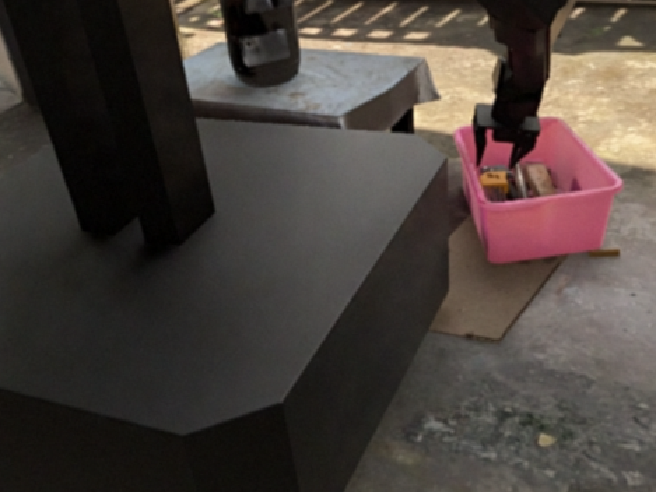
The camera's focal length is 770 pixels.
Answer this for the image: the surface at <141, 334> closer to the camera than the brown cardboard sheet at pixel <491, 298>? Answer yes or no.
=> yes
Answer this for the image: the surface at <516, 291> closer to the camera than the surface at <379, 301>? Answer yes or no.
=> no
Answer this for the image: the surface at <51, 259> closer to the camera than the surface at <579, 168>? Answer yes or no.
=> yes
